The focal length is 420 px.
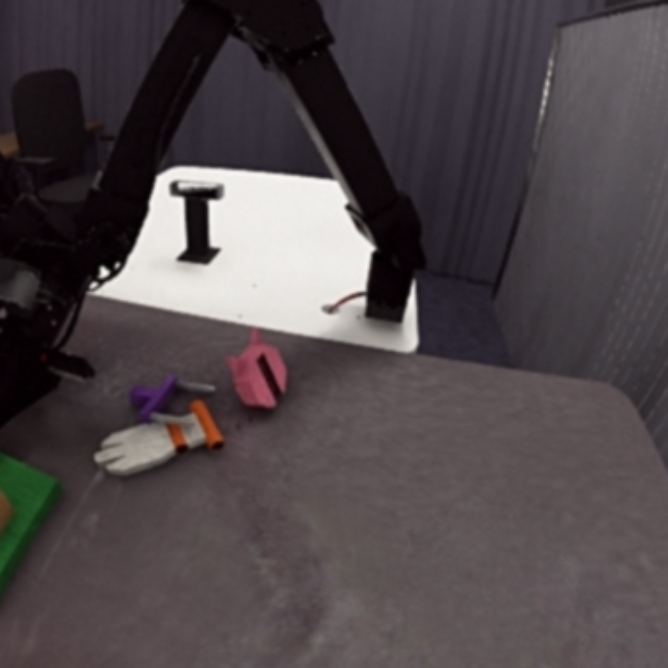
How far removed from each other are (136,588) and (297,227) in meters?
0.681

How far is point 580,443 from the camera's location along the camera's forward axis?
398 millimetres

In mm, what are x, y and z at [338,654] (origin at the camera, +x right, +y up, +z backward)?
(4, -214, -222)

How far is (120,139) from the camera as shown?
0.294m

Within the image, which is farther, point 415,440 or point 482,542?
point 415,440

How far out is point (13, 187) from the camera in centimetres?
48.2

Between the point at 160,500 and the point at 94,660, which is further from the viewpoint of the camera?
the point at 160,500

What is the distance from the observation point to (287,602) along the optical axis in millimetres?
251

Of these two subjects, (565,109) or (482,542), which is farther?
(565,109)

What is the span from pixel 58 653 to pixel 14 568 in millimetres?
76

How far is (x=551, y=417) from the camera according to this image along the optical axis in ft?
1.413

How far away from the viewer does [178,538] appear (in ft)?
0.913

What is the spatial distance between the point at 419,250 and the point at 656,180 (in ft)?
2.721

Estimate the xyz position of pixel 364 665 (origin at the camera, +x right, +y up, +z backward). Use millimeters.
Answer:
(22, -220, -217)

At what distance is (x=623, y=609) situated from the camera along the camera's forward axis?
0.783ft

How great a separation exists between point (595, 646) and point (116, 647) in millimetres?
344

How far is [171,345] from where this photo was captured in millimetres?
464
